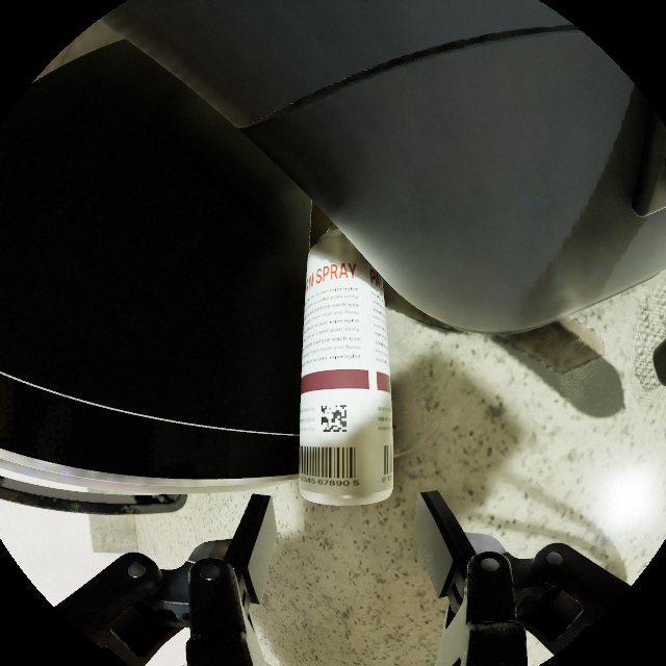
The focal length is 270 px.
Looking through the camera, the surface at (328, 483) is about 11.5 cm away.
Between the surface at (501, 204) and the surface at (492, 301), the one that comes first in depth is the surface at (501, 204).
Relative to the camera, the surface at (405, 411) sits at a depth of 15.9 cm.
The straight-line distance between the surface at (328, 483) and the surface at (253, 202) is 18.7 cm.
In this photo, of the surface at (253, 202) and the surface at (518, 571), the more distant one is the surface at (253, 202).
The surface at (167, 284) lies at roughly 11.0 cm from the camera.
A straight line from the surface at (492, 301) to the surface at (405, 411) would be 9.2 cm long.
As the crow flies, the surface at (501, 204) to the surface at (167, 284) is 13.2 cm.
